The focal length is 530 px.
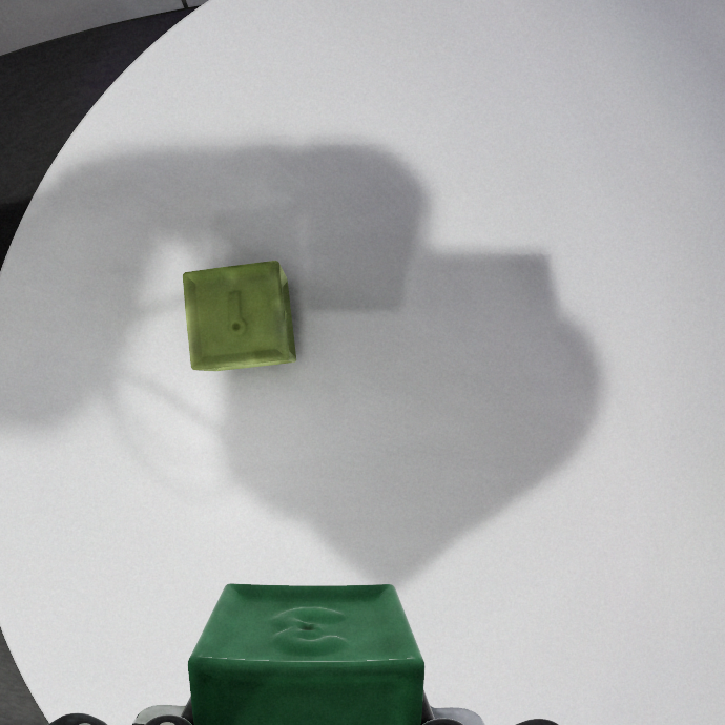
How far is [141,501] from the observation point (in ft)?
1.05

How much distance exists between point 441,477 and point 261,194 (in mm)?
218

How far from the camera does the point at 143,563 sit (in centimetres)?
31.9

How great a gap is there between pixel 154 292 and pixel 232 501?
5.69 inches

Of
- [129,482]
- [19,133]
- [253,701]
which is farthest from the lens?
[19,133]

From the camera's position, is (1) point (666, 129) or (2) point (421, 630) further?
(1) point (666, 129)

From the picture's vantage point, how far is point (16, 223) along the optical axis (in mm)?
1036

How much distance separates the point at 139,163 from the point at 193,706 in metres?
0.33

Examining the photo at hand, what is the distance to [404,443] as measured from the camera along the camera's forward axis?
1.088 feet

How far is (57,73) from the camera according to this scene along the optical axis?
1.05 meters

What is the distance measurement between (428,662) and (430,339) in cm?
22.3

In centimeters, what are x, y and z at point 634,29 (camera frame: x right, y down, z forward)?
(24.3, -28.0, 35.4)

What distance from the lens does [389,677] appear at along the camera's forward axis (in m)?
0.11

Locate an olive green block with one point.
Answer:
[254,328]

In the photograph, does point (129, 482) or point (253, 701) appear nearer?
point (253, 701)

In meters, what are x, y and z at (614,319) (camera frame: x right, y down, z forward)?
(0.177, -0.027, 0.343)

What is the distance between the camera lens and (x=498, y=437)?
13.21 inches

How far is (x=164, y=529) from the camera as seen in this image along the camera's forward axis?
12.63 inches
